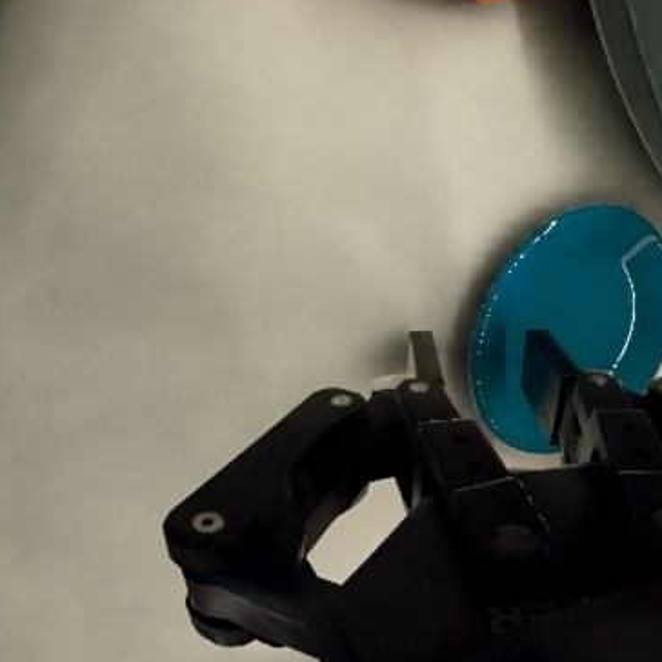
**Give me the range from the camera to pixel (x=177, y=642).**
20.8 centimetres

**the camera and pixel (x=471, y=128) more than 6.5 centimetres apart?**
yep

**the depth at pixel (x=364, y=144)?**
14.9 centimetres

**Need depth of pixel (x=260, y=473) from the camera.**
9.6 centimetres

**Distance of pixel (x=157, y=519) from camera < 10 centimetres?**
nope

